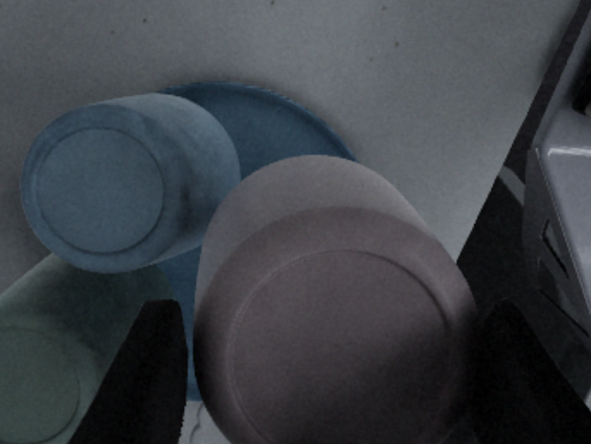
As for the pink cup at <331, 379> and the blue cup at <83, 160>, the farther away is the blue cup.
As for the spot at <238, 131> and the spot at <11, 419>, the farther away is the spot at <238, 131>.
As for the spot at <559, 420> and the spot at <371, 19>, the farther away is the spot at <371, 19>.
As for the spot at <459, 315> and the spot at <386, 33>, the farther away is the spot at <386, 33>.
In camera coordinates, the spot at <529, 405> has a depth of 9 centimeters.
